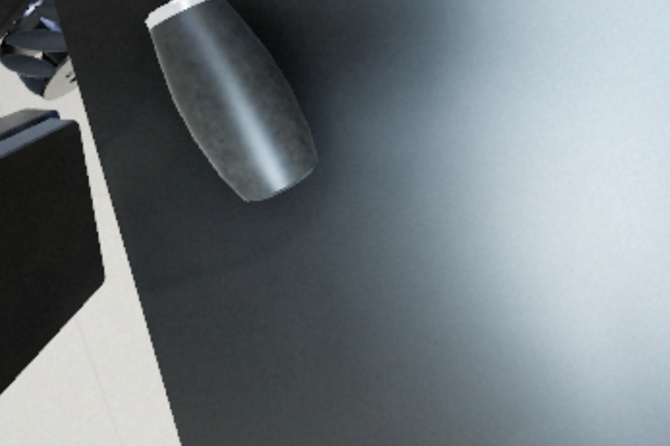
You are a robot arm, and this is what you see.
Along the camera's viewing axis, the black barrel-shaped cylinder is 13.4 cm out.
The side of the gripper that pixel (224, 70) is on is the left.
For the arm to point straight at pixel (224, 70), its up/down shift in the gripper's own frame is 0.7 cm up.
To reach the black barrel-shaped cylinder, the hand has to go left.
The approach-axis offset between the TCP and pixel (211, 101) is 6.1 cm.
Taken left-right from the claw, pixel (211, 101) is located 4.4 cm left.
